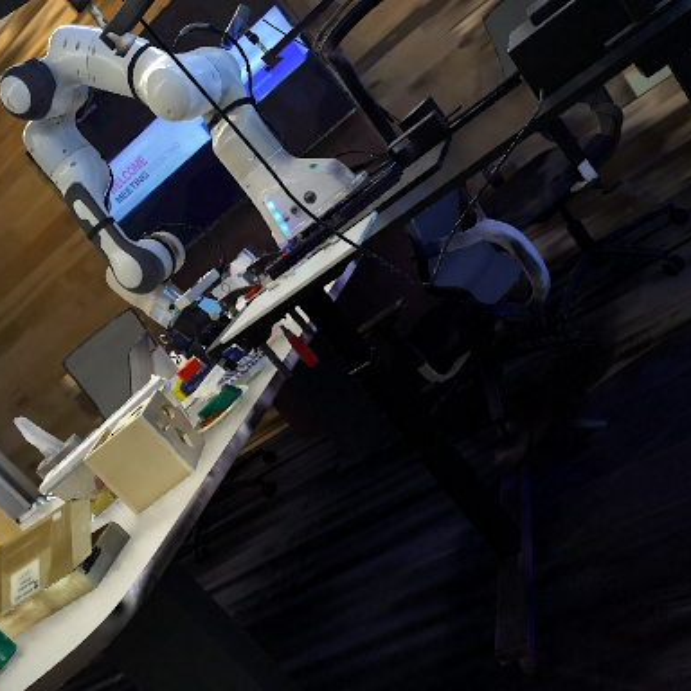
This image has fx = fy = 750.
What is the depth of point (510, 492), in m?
1.90
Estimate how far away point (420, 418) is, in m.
1.61
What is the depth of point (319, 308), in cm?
151.5
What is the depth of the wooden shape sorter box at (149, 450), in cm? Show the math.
Actual size ~ 19.0 cm
Edge pixels: (106, 485), (188, 421)
Size in pixels = sqrt((188 - 106)**2 + (485 - 421)**2) = 104 px
Depth = focal length * actual size / size in pixels = 750 * 19.0 / 104 = 137.0 cm
